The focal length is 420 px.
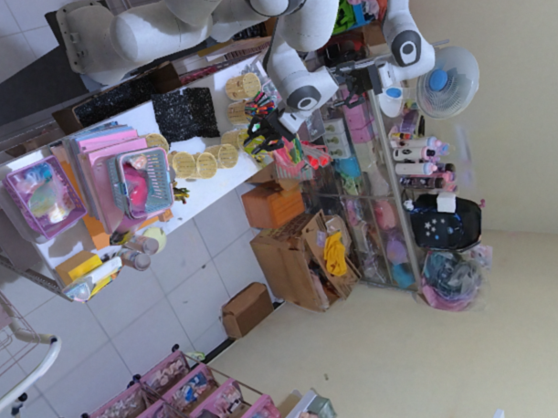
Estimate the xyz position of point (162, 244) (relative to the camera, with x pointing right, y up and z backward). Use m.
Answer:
(-0.376, -0.113, -1.365)

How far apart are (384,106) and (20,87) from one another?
1748mm

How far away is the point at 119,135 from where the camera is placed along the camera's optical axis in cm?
110.7

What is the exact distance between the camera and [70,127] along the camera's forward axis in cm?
150.9

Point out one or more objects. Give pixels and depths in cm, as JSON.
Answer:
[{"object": "fan", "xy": [435, 91], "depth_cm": 213.5}, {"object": "black speckled sheet", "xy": [199, 106], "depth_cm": 145.4}, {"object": "notebook pack", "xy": [100, 208], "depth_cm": 106.2}, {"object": "cylindrical container", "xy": [137, 261], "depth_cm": 118.9}, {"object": "purple basket", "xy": [62, 224], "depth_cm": 98.0}]

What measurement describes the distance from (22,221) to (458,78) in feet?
6.227

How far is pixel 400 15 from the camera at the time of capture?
1.276 m

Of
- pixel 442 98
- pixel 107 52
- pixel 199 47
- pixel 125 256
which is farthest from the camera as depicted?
pixel 442 98

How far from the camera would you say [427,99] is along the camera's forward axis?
7.161 feet

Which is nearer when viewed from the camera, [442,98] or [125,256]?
[125,256]

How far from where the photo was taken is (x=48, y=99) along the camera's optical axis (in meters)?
1.400

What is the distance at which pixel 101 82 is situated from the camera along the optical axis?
3.908 ft

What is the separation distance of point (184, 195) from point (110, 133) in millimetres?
264

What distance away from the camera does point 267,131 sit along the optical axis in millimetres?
1282

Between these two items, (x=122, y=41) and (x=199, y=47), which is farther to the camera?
(x=199, y=47)

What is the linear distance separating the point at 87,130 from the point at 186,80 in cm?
87.4

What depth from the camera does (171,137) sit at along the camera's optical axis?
54.24 inches

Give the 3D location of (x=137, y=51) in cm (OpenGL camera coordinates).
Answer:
(-29.7, 33.0, -88.8)
